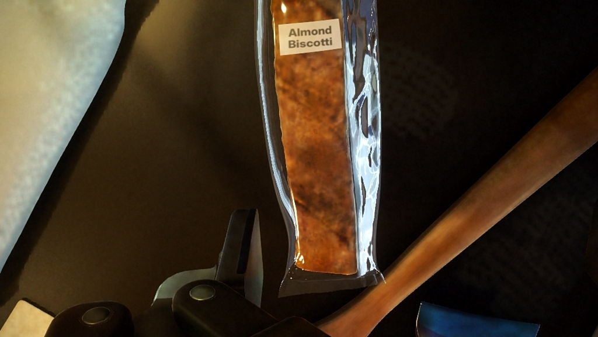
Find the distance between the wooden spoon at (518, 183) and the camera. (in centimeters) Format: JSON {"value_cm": 23.3}
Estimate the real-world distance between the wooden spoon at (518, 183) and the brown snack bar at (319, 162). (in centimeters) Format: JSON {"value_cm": 8.0}
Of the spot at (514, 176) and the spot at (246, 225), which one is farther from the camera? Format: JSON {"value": "spot at (514, 176)"}
